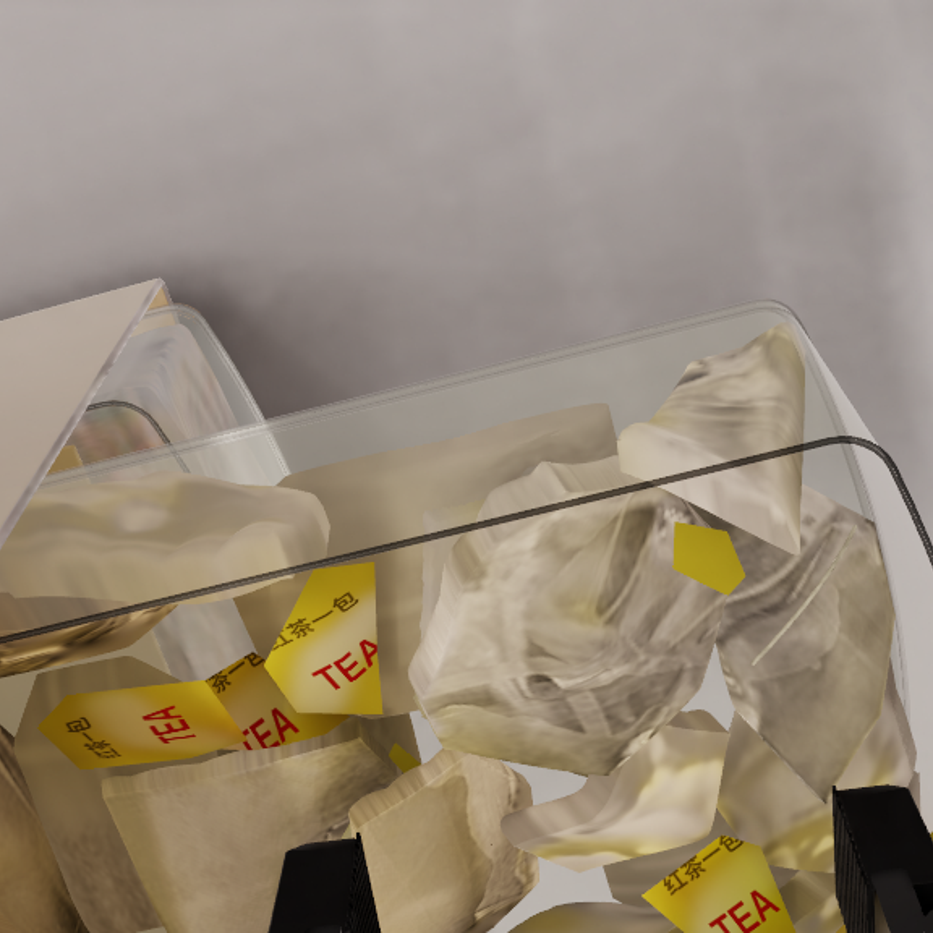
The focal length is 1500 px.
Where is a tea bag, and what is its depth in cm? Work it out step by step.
Position in the image: (195, 713)
Opposite edges: (45, 735), (229, 715)
Apparent size = √((229 - 45)² + (735 - 715)²) = 185 px
Physical size ≈ 2.6 cm
Distance from the camera = focal length × physical size / apparent size = 1500 × 2.6 / 185 = 21.1 cm
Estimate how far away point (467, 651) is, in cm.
21.5
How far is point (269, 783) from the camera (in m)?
0.238
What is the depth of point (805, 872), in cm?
25.3
